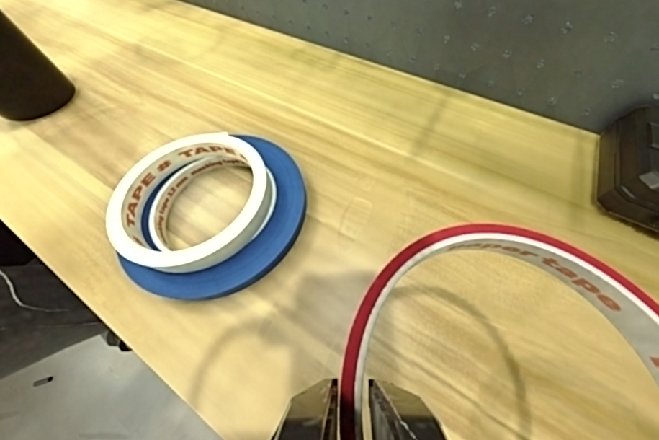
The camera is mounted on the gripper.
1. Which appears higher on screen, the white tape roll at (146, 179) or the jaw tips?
the white tape roll at (146, 179)
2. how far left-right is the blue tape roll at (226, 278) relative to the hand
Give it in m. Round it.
left by 0.07 m
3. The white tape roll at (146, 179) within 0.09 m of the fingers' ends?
no
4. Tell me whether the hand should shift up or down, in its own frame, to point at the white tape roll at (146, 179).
up
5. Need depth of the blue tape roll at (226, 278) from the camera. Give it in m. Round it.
0.13 m
